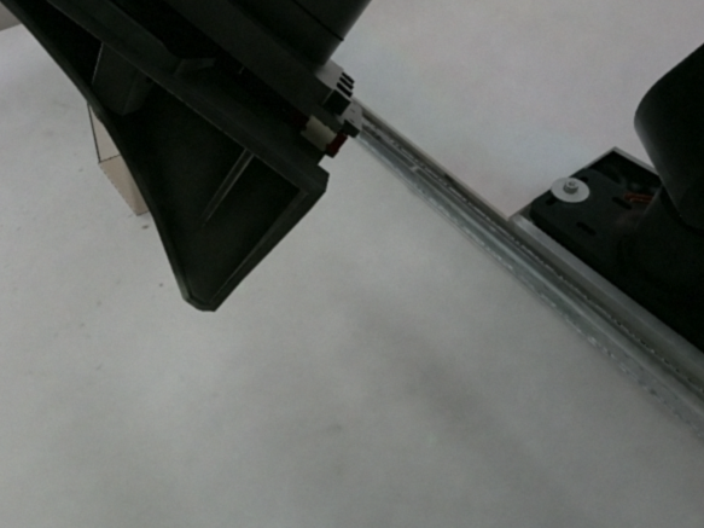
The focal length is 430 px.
Q1. Tell which is farther away: the spot at (202, 411) or the spot at (211, 282).
A) the spot at (211, 282)
B) the spot at (202, 411)
A1. B)

Q2. Tell which is farther away: the spot at (135, 91) or the spot at (259, 453).
A) the spot at (135, 91)
B) the spot at (259, 453)
A2. B)

Q3. Tell which is farther away: the spot at (336, 481) or the spot at (582, 186).
A) the spot at (336, 481)
B) the spot at (582, 186)
A3. B)

Q4. Calculate the distance from the spot at (279, 25) to the spot at (135, 91).
A) 3 centimetres
B) 2 centimetres
C) 4 centimetres
A4. C)

Q5. Compute the norm of the vector from the spot at (202, 411) to the spot at (336, 481).
A) 10 centimetres
B) 20 centimetres
A5. A)

